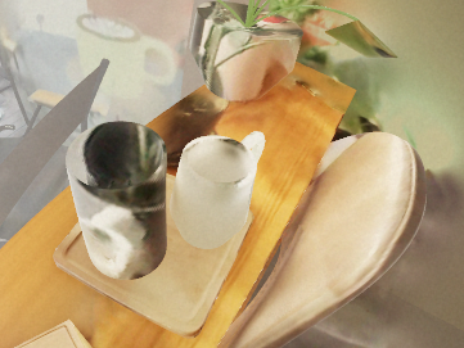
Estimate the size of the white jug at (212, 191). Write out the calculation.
Actual size ≈ 13.4 cm
Endpoints: (199, 247), (225, 137)
Size in the image = sqrt((225 - 199)^2 + (247 - 137)^2) = 113 px
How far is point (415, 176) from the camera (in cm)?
34.2
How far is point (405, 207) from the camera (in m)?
0.308
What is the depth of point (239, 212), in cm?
35.1
